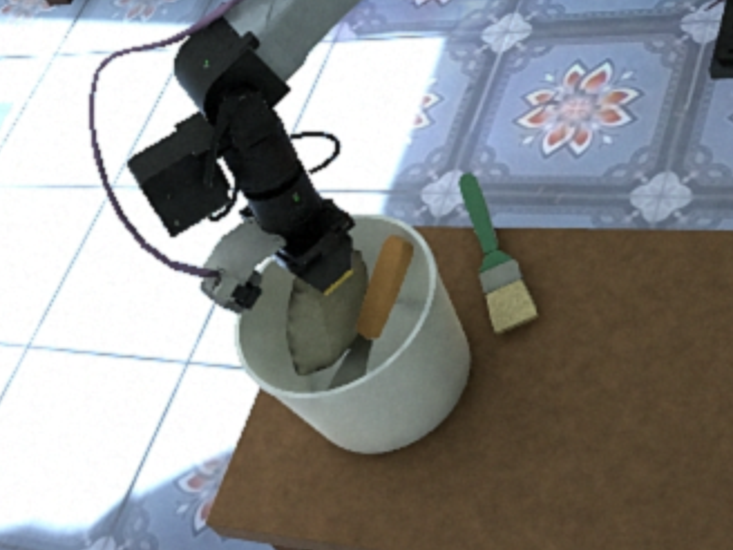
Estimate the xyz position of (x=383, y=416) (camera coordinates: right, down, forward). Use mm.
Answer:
(15, 127, 1154)

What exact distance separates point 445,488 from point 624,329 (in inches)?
8.62

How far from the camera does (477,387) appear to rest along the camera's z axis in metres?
1.21

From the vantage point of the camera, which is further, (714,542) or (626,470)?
(626,470)

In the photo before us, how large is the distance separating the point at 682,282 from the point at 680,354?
0.08m

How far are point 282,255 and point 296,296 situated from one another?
0.07 m

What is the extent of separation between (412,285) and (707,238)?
0.29 meters

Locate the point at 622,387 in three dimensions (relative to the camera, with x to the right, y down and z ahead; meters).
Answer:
(0.228, 0.101, 1.144)

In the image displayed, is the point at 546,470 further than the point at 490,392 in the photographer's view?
No

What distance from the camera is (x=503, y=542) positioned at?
110.3 centimetres

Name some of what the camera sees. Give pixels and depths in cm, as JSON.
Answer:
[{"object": "putty knife", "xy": [398, 247], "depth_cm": 117.9}, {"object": "paint brush", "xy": [512, 311], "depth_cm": 123.0}]

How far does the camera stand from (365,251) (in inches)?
49.31

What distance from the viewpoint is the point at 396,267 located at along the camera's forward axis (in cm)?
118.1

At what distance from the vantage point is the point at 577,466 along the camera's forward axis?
1117 mm

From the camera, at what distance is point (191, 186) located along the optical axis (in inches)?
40.82

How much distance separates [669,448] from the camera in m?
1.09

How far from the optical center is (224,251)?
3.672 ft

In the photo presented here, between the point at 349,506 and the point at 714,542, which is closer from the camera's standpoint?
the point at 714,542
